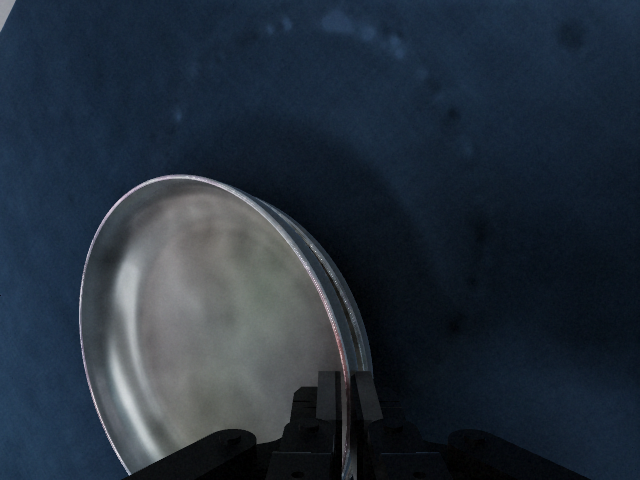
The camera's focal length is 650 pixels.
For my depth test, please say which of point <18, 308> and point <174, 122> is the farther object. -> point <18, 308>
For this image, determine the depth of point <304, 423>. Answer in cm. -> 15.4
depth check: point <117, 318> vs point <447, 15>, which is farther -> point <117, 318>
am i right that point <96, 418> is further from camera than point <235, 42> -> Yes
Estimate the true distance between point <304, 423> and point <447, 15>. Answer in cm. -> 13.0
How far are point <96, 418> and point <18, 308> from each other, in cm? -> 7.5
